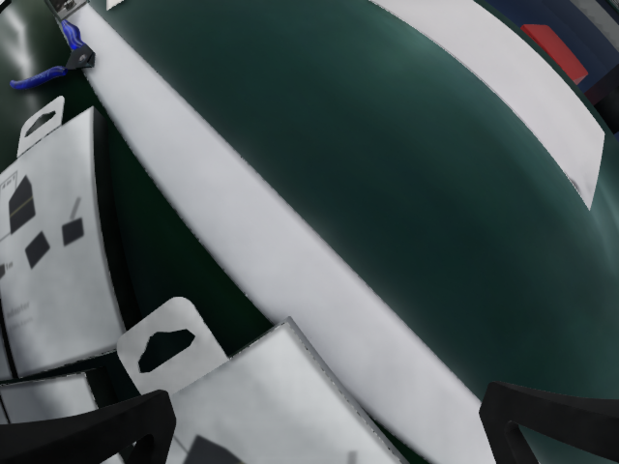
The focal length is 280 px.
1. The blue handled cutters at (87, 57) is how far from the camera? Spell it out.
fourteen centimetres
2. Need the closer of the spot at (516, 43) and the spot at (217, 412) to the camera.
the spot at (217, 412)
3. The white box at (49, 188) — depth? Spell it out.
eleven centimetres
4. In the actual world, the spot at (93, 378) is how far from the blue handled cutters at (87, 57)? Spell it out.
twenty-one centimetres
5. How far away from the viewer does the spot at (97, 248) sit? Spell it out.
ten centimetres
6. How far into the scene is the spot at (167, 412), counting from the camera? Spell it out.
seven centimetres
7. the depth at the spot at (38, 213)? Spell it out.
ten centimetres
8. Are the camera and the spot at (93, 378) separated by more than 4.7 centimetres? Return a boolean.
true
